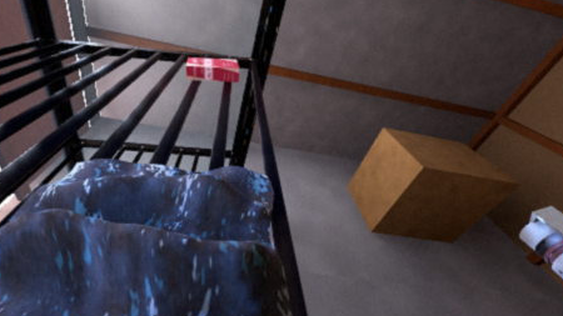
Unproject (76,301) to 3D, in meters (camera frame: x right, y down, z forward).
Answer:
(-0.092, 0.065, 0.092)

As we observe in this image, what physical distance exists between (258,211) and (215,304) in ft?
0.186

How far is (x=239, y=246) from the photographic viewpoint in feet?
0.339

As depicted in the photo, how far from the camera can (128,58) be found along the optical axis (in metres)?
0.418

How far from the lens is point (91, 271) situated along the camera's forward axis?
9.4 cm

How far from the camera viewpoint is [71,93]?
26.5 cm

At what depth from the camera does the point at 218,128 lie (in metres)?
0.251

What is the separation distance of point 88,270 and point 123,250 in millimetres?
24

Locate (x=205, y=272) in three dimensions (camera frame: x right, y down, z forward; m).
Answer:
(-0.034, 0.049, 0.097)

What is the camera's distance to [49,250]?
0.288ft

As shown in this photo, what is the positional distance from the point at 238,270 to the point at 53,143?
8.27 inches

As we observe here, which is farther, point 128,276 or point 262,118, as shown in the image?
point 262,118

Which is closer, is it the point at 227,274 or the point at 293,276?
the point at 227,274

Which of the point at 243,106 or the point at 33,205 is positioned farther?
the point at 243,106

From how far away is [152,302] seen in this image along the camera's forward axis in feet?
0.307

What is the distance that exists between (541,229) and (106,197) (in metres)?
0.631

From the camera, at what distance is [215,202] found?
0.456 ft
